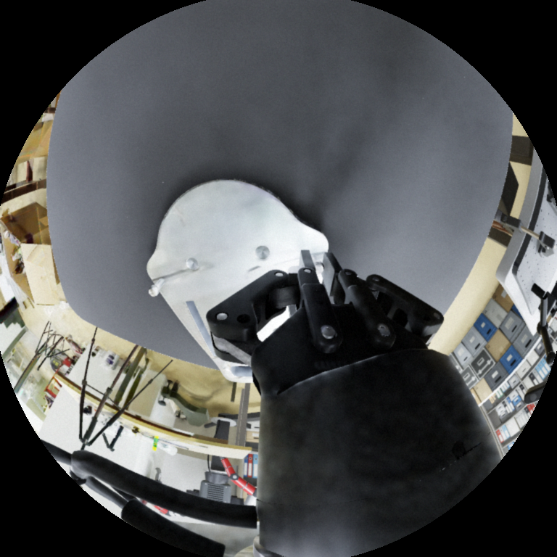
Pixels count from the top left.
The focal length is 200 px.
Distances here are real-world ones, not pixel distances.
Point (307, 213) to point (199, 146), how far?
~12.2 centimetres

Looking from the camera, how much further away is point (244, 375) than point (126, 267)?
~7.4 centimetres

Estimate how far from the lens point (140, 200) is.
~16.3 centimetres

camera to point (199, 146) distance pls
~14.3 centimetres

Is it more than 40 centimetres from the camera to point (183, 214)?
no

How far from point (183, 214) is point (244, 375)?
~23.9 centimetres

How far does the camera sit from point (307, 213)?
~17.9 centimetres

